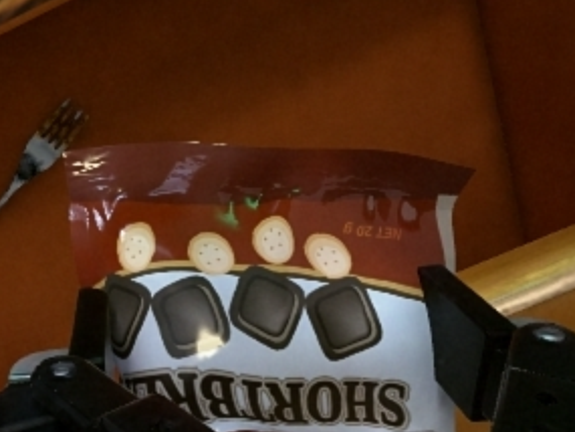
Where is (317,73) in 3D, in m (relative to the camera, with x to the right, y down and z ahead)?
(0.016, -0.094, 0.477)

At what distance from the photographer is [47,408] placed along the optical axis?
0.103 meters

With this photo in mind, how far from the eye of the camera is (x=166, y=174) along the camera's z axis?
161 millimetres

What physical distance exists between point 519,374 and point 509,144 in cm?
43.6

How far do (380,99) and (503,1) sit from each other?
8.9 centimetres

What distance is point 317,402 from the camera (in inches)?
5.80

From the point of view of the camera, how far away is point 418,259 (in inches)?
6.64

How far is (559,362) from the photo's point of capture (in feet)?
0.396

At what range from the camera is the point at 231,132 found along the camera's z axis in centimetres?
47.2

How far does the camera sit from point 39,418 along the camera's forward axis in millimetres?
103

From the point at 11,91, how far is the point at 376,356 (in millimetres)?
360

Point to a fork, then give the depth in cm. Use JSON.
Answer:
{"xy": [31, 162], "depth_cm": 43.8}

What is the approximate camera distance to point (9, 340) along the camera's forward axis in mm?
473

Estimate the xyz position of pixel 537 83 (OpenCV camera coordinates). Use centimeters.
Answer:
(14.7, -7.7, 45.9)

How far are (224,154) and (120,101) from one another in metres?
0.305
